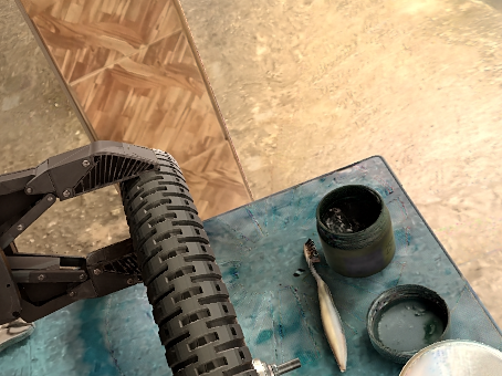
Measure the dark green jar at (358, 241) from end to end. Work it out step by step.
Actual size: about 11.2 cm
Edge pixels: (343, 185), (368, 276)
Size in pixels = sqrt((368 - 343)^2 + (276 - 185)^2) = 94 px
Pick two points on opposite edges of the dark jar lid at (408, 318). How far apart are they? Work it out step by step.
Actual size: about 9.4 cm
Edge pixels: (371, 340), (443, 299)
Size in pixels = sqrt((443 - 371)^2 + (340 - 299)^2) = 83 px
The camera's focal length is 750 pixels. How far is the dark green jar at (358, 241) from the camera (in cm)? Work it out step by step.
Distance from the camera = focal length * actual size / size in pixels = 750 * 11.2 / 94 = 89.4 cm
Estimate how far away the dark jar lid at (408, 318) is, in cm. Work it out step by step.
Distance from the camera = focal length * actual size / size in pixels = 750 * 9.4 / 83 = 84.9 cm
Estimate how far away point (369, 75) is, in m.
2.40
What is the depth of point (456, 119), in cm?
212.4
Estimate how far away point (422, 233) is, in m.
0.94
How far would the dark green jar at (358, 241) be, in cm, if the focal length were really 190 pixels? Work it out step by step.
Distance from the camera = focal length * actual size / size in pixels = 190 * 11.2 / 94 = 22.6 cm
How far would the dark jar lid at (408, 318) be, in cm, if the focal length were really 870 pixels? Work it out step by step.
Distance from the camera = focal length * actual size / size in pixels = 870 * 9.4 / 83 = 98.5 cm
